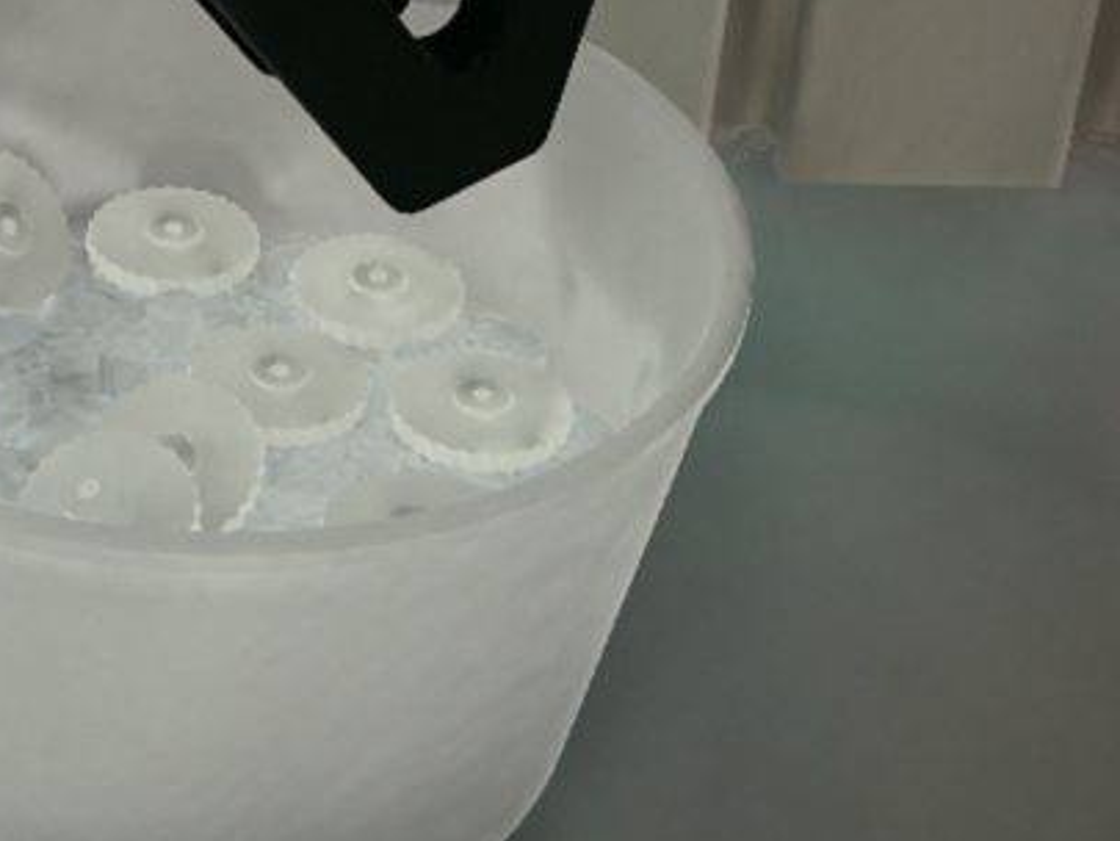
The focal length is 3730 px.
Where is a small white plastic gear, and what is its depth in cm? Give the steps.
Location: (164, 253)
Edge pixels: (85, 240), (259, 240)
Size in the image = 259 - 85 = 174 px
Physical size ≈ 1.6 cm
Depth = focal length * physical size / size in the image = 3730 * 1.6 / 174 = 34.3 cm
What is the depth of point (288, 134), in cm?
35.4
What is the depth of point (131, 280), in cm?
33.9
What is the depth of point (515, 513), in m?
0.281
